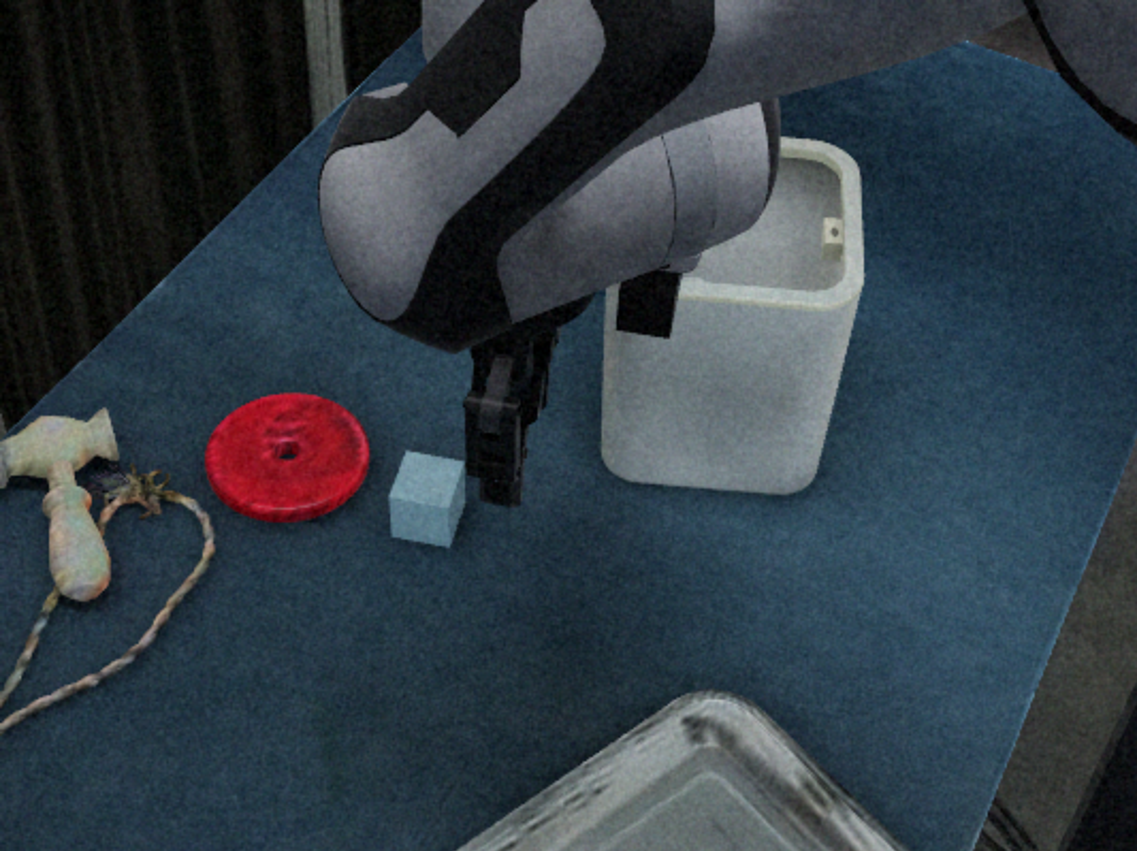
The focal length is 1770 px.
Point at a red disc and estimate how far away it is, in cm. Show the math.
Pixel: (237, 448)
Opposite edges: (204, 457), (369, 457)
Size in pixels = 369 - 204 = 165 px
Actual size: about 9.6 cm
Depth = focal length * actual size / size in pixels = 1770 * 9.6 / 165 = 103.0 cm
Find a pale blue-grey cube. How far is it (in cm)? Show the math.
Pixel: (427, 483)
Opposite edges: (419, 541), (434, 456)
Size in pixels = sqrt((434 - 419)^2 + (541 - 456)^2) = 86 px
Actual size: about 5.0 cm
Depth = focal length * actual size / size in pixels = 1770 * 5.0 / 86 = 102.9 cm
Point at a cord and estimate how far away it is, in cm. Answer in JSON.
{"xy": [124, 489], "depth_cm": 103.0}
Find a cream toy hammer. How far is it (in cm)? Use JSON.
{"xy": [84, 553], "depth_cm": 97.1}
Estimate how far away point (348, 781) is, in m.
0.923
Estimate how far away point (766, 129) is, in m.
0.676
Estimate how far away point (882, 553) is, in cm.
105.5
